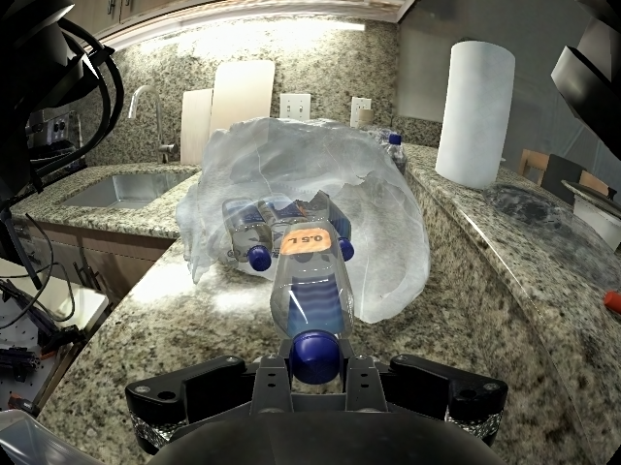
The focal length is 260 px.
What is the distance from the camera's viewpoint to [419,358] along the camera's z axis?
0.10 metres

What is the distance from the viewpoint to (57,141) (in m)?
0.89

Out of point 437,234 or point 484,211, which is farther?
point 437,234

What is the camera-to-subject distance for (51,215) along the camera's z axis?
20.25 inches

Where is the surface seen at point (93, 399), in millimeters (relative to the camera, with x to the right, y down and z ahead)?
(-219, 169, 156)

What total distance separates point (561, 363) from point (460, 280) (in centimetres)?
22.0

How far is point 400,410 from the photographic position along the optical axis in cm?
6.5

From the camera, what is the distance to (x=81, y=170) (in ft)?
3.35

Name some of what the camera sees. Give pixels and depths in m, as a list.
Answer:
- wooden board [195,126]: 0.911 m
- clear bottle [313,293]: 0.169 m
- white paper towel roll [472,142]: 0.395 m

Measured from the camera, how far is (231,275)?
0.36m

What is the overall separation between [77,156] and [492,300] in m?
0.39

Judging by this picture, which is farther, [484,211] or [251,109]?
[251,109]

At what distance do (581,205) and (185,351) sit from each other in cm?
62.0

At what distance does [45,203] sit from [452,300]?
1239 mm

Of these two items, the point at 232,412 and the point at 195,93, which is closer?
the point at 232,412

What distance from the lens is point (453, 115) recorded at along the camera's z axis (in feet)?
1.36

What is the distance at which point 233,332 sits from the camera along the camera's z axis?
0.885 feet

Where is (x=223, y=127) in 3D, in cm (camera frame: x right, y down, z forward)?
(-32.9, -39.8, 88.9)
